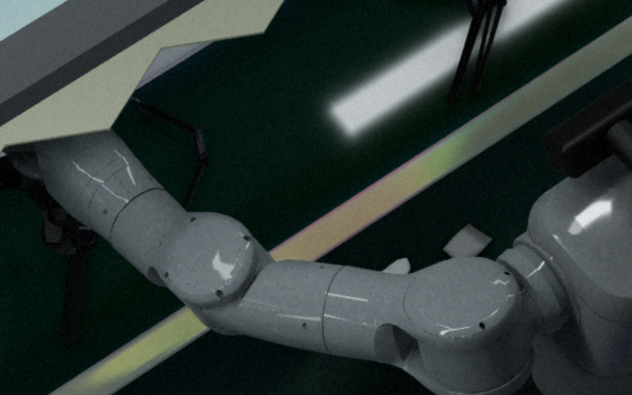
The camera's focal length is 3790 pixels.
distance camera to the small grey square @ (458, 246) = 4.36 m
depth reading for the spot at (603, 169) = 3.84 m
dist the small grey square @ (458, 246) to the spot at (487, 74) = 0.24 m
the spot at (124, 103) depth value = 3.79 m
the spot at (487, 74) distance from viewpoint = 4.48 m
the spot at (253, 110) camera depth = 4.45 m
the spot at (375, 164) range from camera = 4.42 m
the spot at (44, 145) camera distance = 4.04 m
